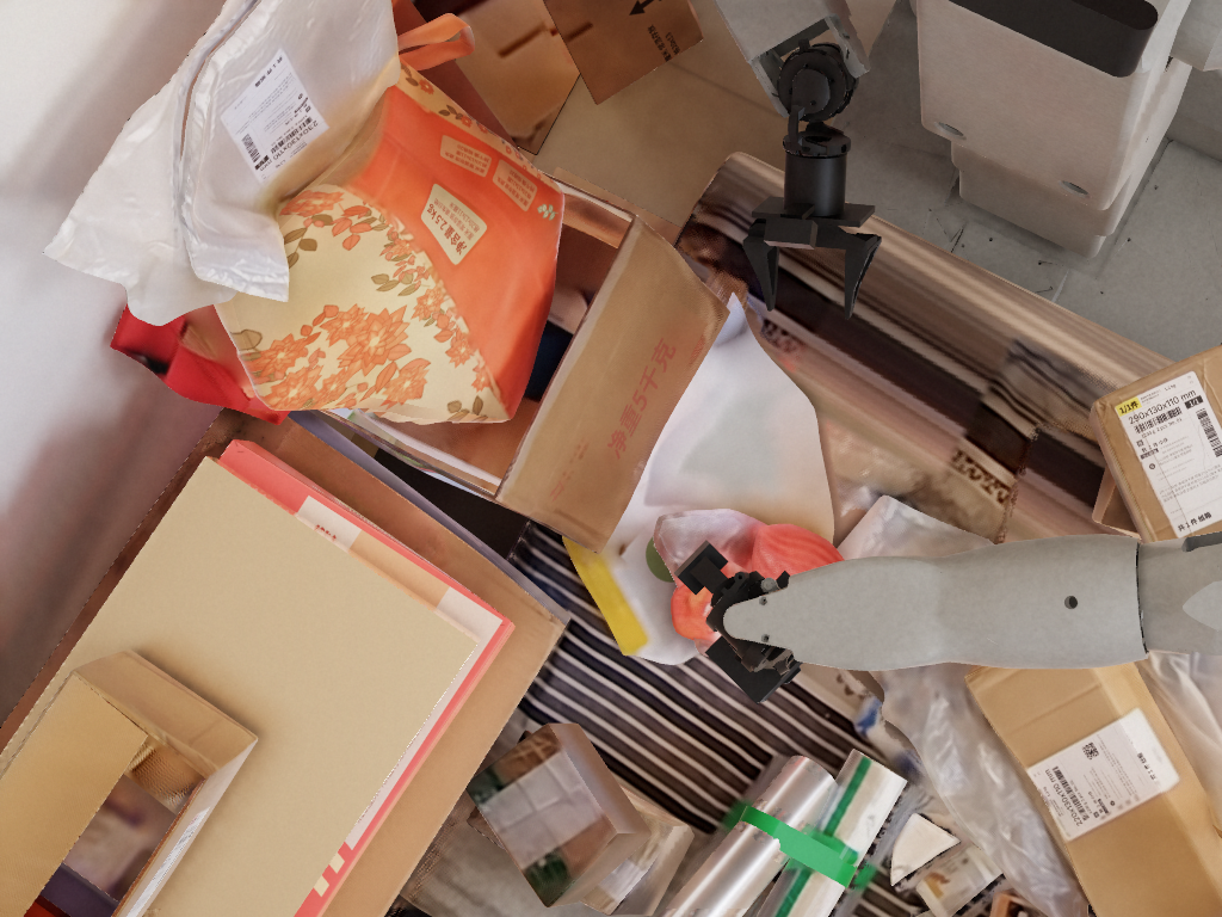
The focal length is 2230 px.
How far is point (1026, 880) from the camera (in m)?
2.083
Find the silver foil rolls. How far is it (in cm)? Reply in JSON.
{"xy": [824, 818], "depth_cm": 216.2}
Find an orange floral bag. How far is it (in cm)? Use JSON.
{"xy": [415, 340], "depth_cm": 189.6}
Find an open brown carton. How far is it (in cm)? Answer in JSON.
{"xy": [646, 334], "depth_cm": 206.4}
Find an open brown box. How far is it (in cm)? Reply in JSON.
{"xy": [193, 737], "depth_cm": 172.4}
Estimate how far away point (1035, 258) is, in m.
2.467
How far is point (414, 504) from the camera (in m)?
2.060
